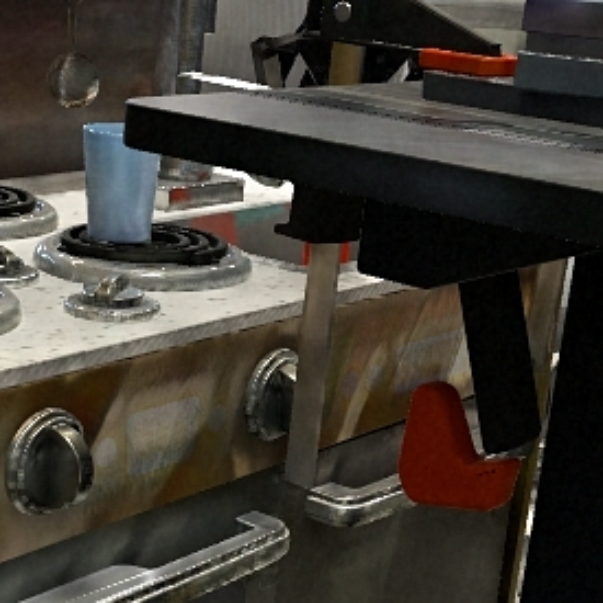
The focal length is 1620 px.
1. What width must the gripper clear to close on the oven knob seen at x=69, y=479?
3.7 centimeters
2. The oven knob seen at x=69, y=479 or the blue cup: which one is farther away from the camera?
The blue cup
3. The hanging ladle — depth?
121.9 centimeters
